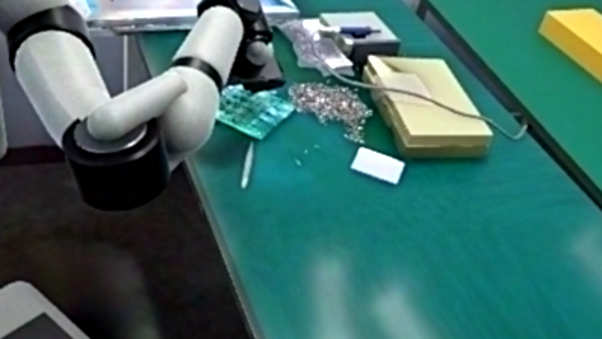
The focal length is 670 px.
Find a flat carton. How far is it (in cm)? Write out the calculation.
Location: (453, 129)
Endpoints: (393, 117), (489, 143)
Size in pixels = √((489 - 393)² + (143 - 117)²) = 99 px
Actual size ≈ 20.9 cm
Distance = focal length × actual size / size in pixels = 670 × 20.9 / 99 = 141.4 cm
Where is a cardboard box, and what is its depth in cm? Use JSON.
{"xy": [386, 114], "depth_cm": 142.4}
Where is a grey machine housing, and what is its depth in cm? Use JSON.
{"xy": [351, 35], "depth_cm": 157.1}
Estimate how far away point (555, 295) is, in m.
1.155
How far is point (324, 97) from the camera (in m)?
1.435
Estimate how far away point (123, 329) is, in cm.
176.6
